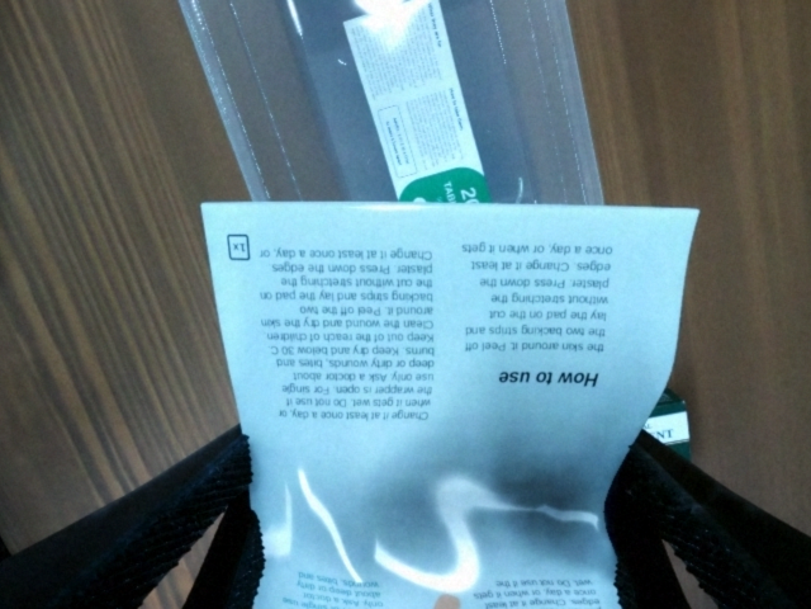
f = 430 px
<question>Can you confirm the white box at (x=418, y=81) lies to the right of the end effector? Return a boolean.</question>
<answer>False</answer>
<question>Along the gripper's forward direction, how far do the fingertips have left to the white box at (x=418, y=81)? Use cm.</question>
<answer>18.4 cm.</answer>
